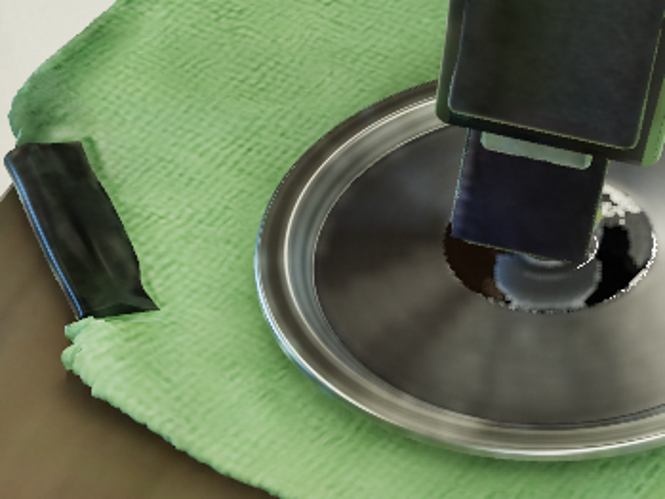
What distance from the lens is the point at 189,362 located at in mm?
492

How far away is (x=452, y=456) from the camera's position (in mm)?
475

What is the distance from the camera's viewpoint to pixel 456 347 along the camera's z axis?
0.485 metres

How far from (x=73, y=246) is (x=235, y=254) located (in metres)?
0.028

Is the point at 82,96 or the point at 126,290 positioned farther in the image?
the point at 82,96

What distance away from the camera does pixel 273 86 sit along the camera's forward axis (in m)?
0.548

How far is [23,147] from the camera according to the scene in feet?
1.748

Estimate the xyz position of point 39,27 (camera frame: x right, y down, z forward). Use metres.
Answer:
(-0.171, -0.129, 1.756)

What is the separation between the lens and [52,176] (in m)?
0.527

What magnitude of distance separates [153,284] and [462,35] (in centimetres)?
12.5

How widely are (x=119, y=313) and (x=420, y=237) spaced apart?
0.052 metres

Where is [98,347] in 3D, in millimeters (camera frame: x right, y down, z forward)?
(-38, 16, 488)

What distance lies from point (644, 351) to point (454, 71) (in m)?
0.094

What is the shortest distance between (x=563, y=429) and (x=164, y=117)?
0.113m

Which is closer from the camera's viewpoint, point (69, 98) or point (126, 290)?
point (126, 290)

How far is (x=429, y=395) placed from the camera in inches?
18.87

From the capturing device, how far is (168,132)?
0.540 m

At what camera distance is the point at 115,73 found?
551 millimetres

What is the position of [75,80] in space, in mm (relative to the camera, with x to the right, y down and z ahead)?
(-47, -31, 548)

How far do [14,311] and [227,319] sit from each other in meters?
0.039
